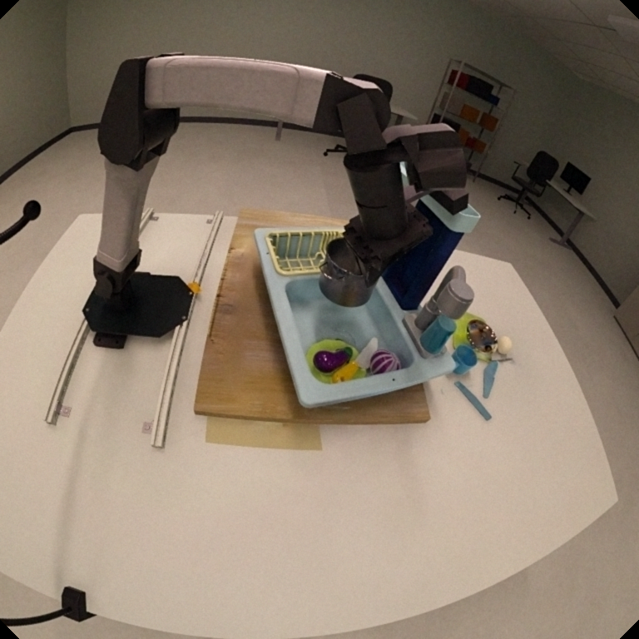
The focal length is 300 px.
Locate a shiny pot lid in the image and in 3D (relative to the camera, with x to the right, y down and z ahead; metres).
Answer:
(486, 339), at (0.407, 0.048, 0.659)

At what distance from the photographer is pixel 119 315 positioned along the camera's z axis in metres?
0.482

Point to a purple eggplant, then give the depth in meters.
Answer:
[340, 356], 0.471 meters

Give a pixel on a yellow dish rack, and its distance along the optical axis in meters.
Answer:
(310, 271), 0.525 meters

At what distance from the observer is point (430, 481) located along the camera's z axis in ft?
1.410

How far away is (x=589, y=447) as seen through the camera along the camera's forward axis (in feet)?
1.690

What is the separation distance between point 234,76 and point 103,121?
0.154 metres

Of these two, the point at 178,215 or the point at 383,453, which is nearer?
the point at 383,453

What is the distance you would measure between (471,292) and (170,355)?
0.455 meters

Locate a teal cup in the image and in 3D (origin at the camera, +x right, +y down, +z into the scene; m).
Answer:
[438,339], at (0.180, 0.030, 0.433)

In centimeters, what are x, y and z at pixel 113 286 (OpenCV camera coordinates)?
(-34.5, -5.5, 42.4)

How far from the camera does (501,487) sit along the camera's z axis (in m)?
0.434

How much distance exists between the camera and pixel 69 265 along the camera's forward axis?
0.555 m

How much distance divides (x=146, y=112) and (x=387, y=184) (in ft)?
0.902

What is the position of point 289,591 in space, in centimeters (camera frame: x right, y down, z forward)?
(-4.1, 36.5, 28.8)

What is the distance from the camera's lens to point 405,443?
47.0 cm

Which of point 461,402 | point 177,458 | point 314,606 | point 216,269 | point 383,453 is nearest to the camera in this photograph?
point 314,606

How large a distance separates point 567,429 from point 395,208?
2.320ft

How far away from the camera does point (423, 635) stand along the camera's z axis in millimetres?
660

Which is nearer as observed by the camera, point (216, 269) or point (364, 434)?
point (364, 434)

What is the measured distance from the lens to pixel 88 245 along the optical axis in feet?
1.997
